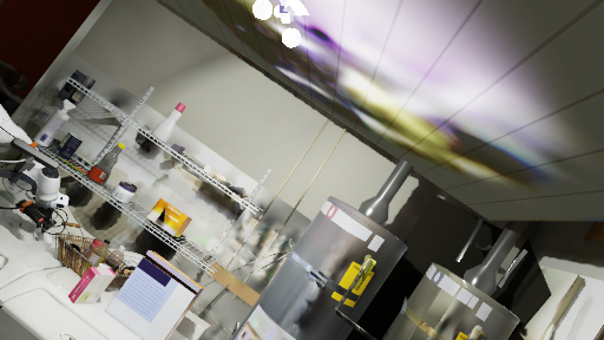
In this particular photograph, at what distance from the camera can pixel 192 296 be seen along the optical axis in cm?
182.5

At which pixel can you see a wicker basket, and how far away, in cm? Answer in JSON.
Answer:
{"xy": [63, 241], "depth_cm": 194.7}

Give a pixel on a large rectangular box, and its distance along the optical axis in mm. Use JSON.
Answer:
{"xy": [158, 295], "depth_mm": 1827}

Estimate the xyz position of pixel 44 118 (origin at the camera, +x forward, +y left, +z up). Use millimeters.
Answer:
(2590, 1530, 305)

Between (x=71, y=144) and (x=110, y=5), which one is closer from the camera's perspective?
(x=71, y=144)

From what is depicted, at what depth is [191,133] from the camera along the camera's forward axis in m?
2.590

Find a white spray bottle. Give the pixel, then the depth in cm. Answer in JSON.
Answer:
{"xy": [56, 122], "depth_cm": 229.5}

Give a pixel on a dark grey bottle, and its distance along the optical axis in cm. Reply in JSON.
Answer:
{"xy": [99, 170], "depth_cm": 228.5}

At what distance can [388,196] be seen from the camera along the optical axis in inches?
87.46

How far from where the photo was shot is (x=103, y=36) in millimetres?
2641

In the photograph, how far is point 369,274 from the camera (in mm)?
2031

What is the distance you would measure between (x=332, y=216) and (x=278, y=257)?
0.588 m

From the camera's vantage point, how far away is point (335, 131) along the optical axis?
101.98 inches

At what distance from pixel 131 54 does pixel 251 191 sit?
110.4 cm

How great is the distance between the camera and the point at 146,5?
265.7cm

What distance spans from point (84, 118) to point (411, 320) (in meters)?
2.147

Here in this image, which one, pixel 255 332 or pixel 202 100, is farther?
pixel 202 100

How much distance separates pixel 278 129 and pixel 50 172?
1.216 metres

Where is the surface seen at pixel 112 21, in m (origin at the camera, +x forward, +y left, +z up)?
(2.649, 1.150, 0.899)

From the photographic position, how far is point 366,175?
256.8 centimetres

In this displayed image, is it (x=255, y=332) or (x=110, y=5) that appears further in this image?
(x=110, y=5)

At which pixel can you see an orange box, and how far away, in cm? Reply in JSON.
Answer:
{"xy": [174, 224], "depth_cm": 225.2}
